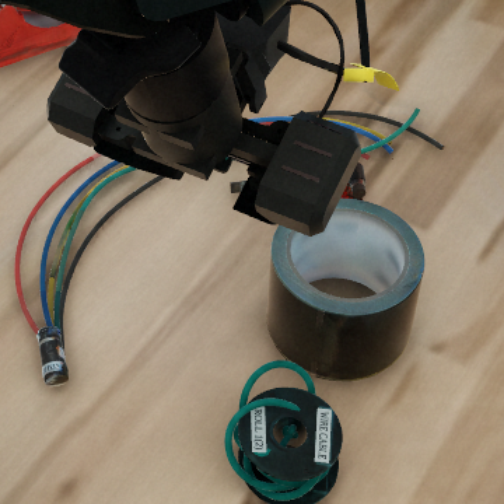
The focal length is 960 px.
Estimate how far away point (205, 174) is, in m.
0.531
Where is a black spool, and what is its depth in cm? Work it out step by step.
Pixel: (303, 464)
Opposite edges: (241, 445), (341, 445)
Apparent span = 341 - 241 = 100 px
True span ≈ 6.2 cm
Depth = focal length * true span / apparent span = 960 * 6.2 / 100 = 59.5 cm
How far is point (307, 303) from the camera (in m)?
0.629
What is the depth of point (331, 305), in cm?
62.6
